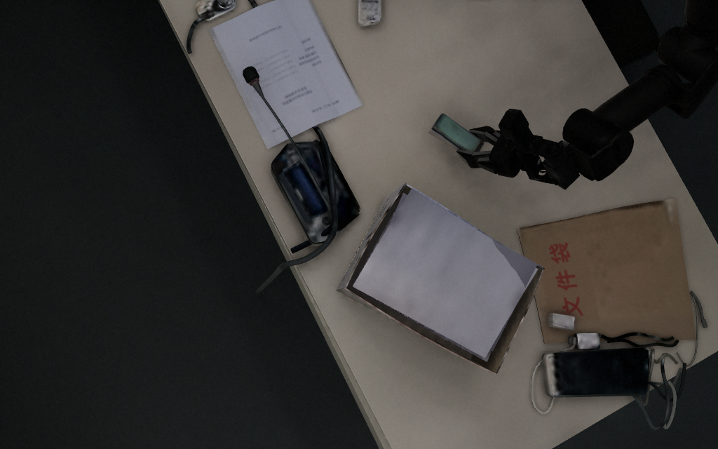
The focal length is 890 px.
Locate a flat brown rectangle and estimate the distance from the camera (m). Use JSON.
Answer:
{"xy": [615, 259], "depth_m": 1.941}

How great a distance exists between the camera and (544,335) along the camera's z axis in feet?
6.23

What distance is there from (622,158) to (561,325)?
392 millimetres

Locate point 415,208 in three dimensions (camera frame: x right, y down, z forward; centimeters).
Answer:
(10.6, -3.1, 167.4)

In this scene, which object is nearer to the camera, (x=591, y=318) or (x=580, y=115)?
(x=580, y=115)

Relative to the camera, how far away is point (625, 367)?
74.08 inches

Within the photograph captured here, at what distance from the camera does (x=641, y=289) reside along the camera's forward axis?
194.1cm

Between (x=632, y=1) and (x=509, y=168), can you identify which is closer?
(x=509, y=168)

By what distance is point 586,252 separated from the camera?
1934mm

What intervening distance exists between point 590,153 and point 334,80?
56.6cm

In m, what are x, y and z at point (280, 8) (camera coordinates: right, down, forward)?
(-0.169, -0.463, 1.909)

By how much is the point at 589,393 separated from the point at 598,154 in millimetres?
531

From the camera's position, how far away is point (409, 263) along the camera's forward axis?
5.498ft

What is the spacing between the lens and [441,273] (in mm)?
1678

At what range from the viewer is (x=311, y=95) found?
6.191 ft

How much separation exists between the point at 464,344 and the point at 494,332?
0.203 feet

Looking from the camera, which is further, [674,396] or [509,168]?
[674,396]

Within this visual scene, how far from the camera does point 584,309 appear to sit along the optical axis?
1918 mm
